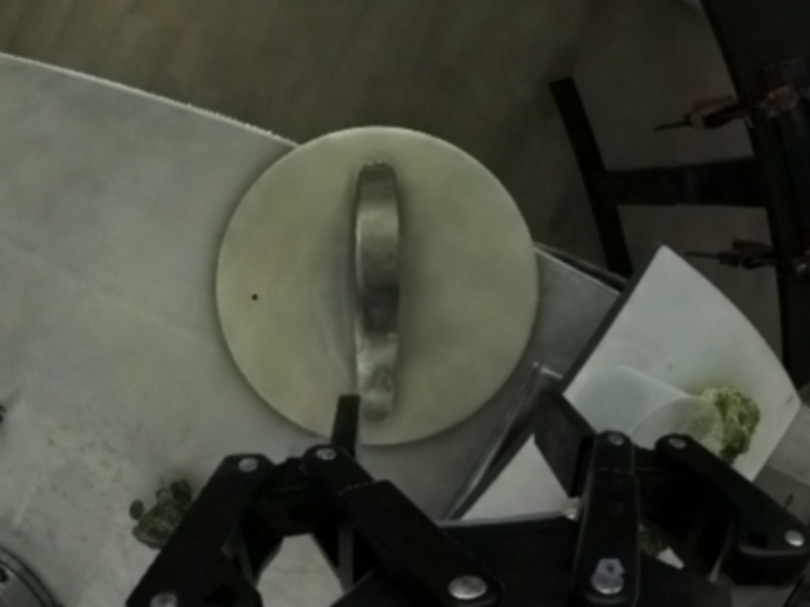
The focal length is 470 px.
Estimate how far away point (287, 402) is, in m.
0.298
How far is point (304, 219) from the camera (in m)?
0.273
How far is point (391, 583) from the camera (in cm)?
7.5
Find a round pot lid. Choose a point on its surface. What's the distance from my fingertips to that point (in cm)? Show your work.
Where the fingertips would meet: pixel (449, 410), depth ≈ 16.6 cm
Round pot lid: pixel (415, 289), depth ≈ 28.0 cm
Forward = object depth − fingertip depth = 28.0 − 16.6 = 11.4 cm
Right of the fingertips ≈ 0.1 cm
Down from the fingertips ≈ -4.8 cm
Straight-line distance = √(forward² + right² + down²) = √(11.4² + 0.1² + (-4.8)²) = 12.4 cm
